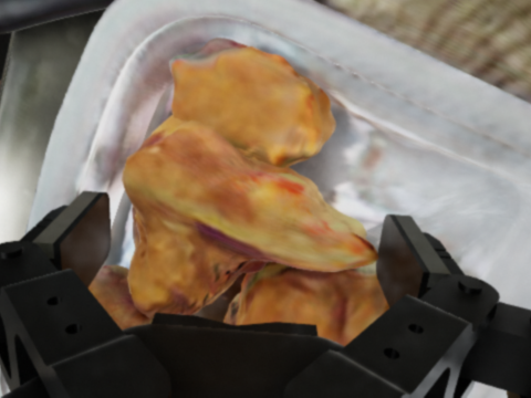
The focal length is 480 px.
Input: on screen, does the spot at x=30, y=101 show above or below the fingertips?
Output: Above.
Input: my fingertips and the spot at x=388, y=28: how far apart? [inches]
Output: ~2.9 inches.
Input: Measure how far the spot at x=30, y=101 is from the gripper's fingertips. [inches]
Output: ~3.9 inches.
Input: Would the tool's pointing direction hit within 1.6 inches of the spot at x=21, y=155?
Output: No.
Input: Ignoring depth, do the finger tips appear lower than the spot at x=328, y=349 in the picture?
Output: No.
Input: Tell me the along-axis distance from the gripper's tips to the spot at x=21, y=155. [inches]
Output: ~1.6 inches.
